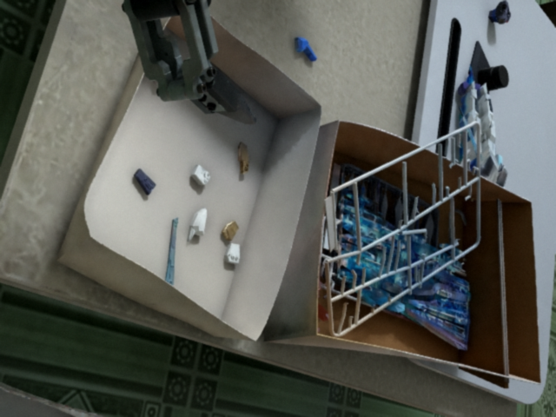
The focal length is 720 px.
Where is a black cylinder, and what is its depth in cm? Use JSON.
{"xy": [499, 75], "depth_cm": 91.3}
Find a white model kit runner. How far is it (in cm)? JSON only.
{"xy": [330, 223], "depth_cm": 62.2}
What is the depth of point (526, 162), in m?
1.033
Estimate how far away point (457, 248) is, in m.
0.812
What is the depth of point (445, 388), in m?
0.873
